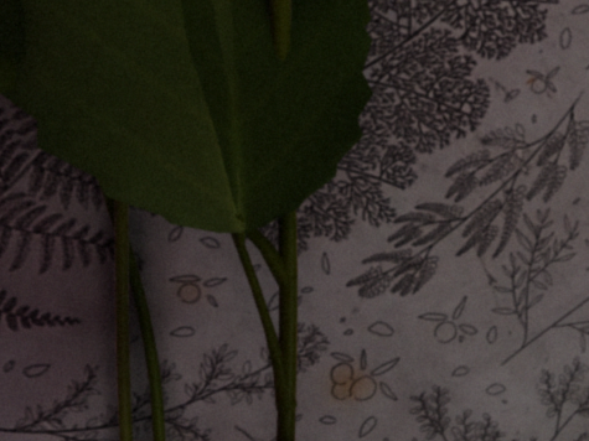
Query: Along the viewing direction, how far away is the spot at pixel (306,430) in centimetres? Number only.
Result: 15.0
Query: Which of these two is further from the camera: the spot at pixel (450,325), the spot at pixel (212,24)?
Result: spot at pixel (450,325)
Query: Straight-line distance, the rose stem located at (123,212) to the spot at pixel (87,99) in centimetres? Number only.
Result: 7.0
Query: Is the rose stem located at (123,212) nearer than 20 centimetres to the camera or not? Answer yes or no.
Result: yes
